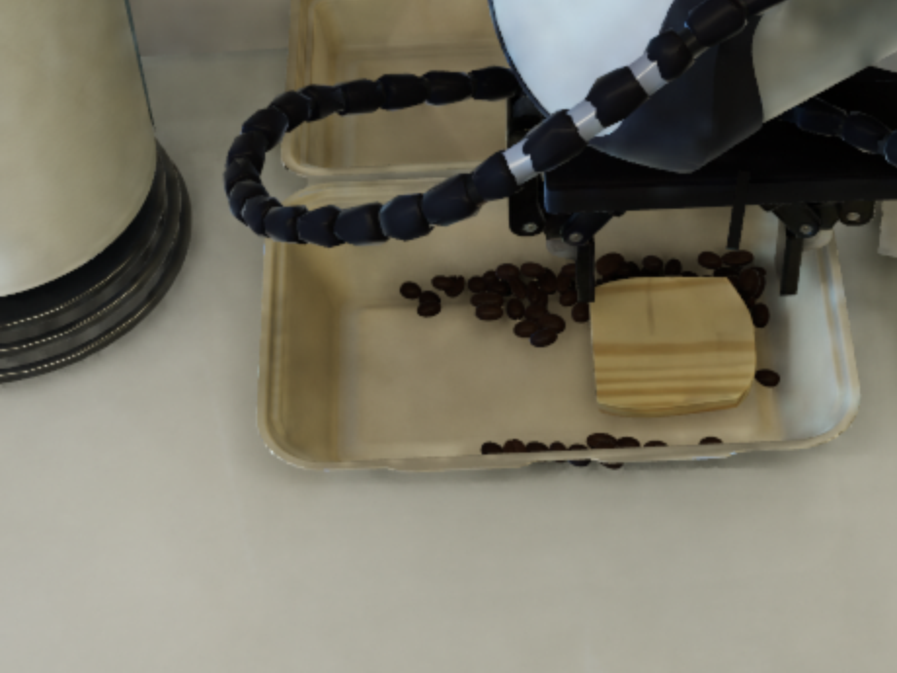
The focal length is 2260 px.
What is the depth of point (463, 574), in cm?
88.6
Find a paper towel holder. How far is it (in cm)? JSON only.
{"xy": [119, 250], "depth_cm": 95.6}
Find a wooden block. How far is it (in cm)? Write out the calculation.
Location: (691, 357)
Endpoints: (592, 351), (754, 339)
Span in pixels = √((754 − 592)² + (351 − 339)²) = 162 px
Actual span ≈ 6.7 cm
Depth = focal length × actual span ÷ span in pixels = 2260 × 6.7 ÷ 162 = 93.5 cm
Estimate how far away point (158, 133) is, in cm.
103.7
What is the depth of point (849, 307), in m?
0.974
